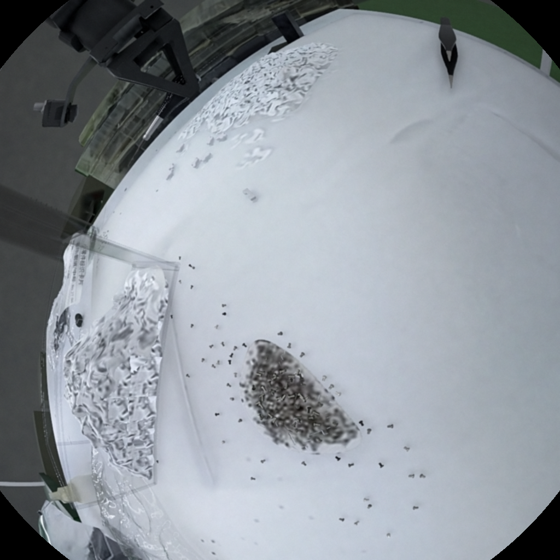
Q1. For the log: distance between the black tweezers near (449, 67) and the surface at (169, 53) in centimeters? Use a full sentence.
A1. Measured point to point, the black tweezers near (449, 67) and the surface at (169, 53) are 23.9 cm apart.

Q2. What is the distance between the camera and the black tweezers near (449, 67) in centimeters? Use a full sentence.
A2. The range from the camera to the black tweezers near (449, 67) is 6.2 cm.

Q3. Which one is farther, camera-wise: the surface at (484, 154) or the surface at (154, 193)? Use a full sentence.
A3. Depth comparison of the surface at (484, 154) and the surface at (154, 193): the farther is the surface at (154, 193).

